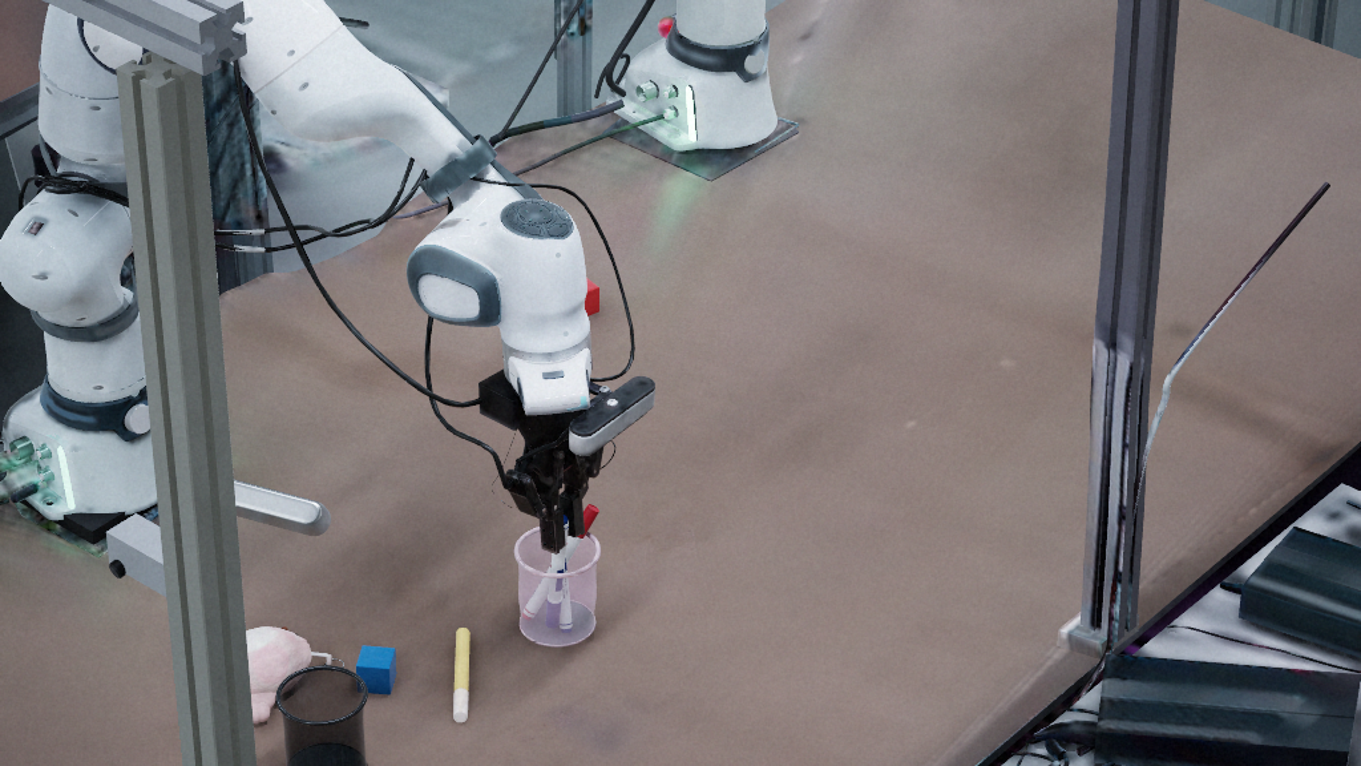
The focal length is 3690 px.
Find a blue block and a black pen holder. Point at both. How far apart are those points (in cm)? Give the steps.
Blue block: pixel (379, 680), depth ≈ 374.8 cm
Black pen holder: pixel (311, 696), depth ≈ 365.5 cm
Offset across the image ≈ 6.0 cm
Depth offset = 374.8 − 365.5 = 9.3 cm
Straight-line distance = √(offset across the image² + depth offset²) = √(6.0² + 9.3²) = 11.1 cm
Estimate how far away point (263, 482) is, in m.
4.062
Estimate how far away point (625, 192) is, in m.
4.566
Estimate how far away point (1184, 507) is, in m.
4.029
